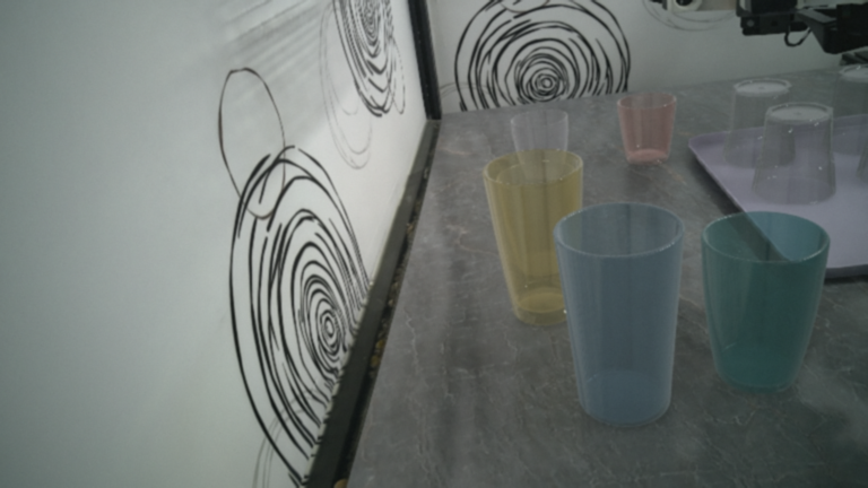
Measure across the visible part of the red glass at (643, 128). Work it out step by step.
Actual size ≈ 6.4 cm
Opposite edges: (620, 128), (672, 128)
Apparent size = 672 − 620 = 52 px
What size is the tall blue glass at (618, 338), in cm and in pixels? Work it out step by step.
Actual size ≈ 15.7 cm
Opposite edges: (618, 202), (618, 425)
Apparent size = 425 − 202 = 223 px
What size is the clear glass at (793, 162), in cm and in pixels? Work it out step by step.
Actual size ≈ 11.3 cm
Opposite edges: (793, 103), (793, 204)
Apparent size = 204 − 103 = 101 px
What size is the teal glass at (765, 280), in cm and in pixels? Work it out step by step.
Actual size ≈ 13.1 cm
Opposite edges: (765, 211), (765, 394)
Apparent size = 394 − 211 = 183 px
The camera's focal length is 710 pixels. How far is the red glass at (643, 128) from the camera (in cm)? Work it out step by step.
Depth = focal length × actual size / apparent size = 710 × 6.4 / 52 = 87.4 cm
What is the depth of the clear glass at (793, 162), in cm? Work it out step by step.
Depth = focal length × actual size / apparent size = 710 × 11.3 / 101 = 79.4 cm
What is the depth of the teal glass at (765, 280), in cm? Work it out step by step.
Depth = focal length × actual size / apparent size = 710 × 13.1 / 183 = 50.8 cm
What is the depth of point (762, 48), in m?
1.251
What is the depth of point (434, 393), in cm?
56.4
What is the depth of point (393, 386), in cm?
58.0
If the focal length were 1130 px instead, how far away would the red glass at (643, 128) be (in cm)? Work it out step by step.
Depth = focal length × actual size / apparent size = 1130 × 6.4 / 52 = 139.1 cm
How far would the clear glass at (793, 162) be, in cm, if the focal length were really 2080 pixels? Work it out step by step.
Depth = focal length × actual size / apparent size = 2080 × 11.3 / 101 = 232.7 cm
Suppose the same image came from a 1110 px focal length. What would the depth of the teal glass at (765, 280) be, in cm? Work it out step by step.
Depth = focal length × actual size / apparent size = 1110 × 13.1 / 183 = 79.5 cm
